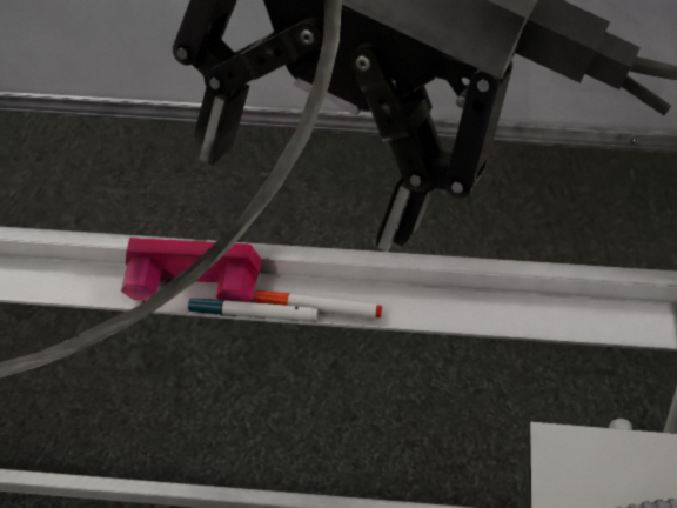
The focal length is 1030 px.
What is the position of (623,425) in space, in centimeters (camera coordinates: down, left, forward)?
(27.8, -46.3, 166.2)

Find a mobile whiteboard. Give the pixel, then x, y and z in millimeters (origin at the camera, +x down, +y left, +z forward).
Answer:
[553, 300], at (50, -230, 1100)

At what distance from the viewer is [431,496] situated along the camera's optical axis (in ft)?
5.592

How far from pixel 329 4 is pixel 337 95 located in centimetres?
20.0

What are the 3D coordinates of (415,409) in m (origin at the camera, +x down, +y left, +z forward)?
(0.278, -0.137, 1.842)

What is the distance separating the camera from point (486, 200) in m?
2.276

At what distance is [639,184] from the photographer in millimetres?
2307

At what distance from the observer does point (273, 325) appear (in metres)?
2.009

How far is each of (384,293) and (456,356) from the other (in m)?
0.848

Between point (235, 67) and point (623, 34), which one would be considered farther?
point (623, 34)

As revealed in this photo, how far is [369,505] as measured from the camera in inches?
56.99

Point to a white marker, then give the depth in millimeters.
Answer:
[377, 312], 1080 millimeters

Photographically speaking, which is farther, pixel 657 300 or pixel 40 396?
pixel 40 396

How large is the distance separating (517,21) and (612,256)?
6.194 feet

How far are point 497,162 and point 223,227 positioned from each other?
65.0 cm

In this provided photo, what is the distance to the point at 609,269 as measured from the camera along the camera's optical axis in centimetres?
109.8

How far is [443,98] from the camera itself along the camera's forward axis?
951mm

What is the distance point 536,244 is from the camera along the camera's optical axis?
2165 mm

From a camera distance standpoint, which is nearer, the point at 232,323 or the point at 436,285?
the point at 436,285
